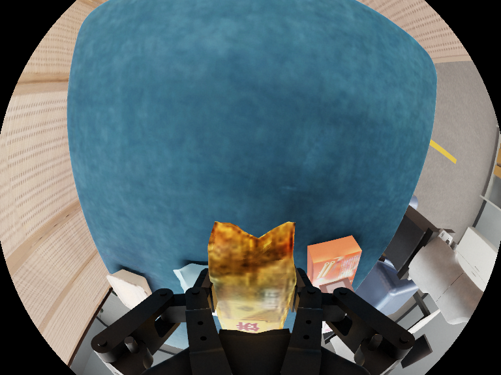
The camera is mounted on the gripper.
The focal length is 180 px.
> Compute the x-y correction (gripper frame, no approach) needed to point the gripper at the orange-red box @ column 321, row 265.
0.114 meters to the right; 0.066 meters down
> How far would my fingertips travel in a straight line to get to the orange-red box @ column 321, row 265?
~0.179 meters
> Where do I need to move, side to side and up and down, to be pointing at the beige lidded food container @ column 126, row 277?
0.307 meters to the left; 0.166 meters down
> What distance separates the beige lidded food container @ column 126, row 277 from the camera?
~0.320 meters
